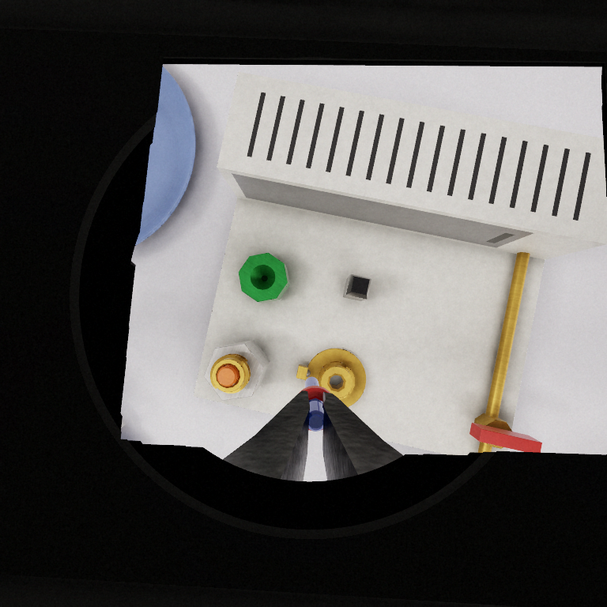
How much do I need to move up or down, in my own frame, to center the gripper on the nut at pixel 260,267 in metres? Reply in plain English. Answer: Approximately 0.038 m up.
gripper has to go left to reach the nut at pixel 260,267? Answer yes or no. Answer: yes
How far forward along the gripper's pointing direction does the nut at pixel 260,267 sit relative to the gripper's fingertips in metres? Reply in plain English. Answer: Close to 0.112 m.
